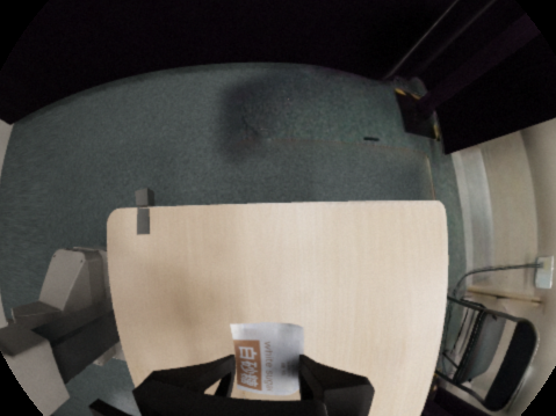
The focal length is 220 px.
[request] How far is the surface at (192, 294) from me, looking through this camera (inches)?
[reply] The depth is 10.4 inches.
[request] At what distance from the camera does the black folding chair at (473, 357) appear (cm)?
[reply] That's 57.8 centimeters.
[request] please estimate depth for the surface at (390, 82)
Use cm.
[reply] Maybe 126.1 centimeters.
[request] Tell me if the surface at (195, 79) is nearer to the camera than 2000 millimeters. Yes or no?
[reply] Yes.
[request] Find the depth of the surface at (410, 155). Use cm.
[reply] Roughly 118.5 centimeters from the viewpoint.
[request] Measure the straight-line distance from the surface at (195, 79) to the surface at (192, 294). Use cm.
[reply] Just about 124.8 centimeters.
